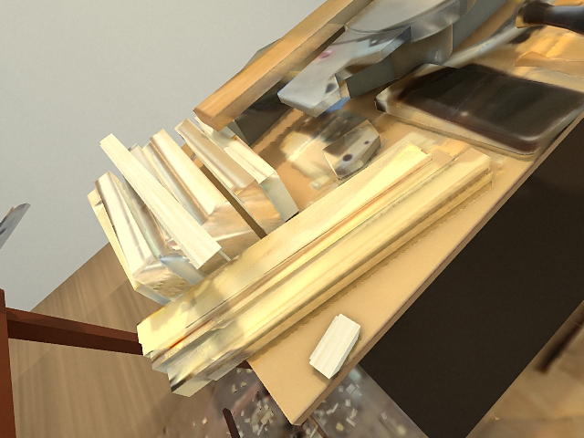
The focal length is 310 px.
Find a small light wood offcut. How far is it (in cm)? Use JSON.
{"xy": [335, 345], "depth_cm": 25.7}
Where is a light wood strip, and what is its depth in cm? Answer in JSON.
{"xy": [183, 225], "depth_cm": 26.6}
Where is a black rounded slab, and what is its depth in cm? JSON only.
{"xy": [512, 126], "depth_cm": 30.6}
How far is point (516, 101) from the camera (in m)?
0.32
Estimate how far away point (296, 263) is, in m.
0.29
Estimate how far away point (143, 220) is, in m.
0.33
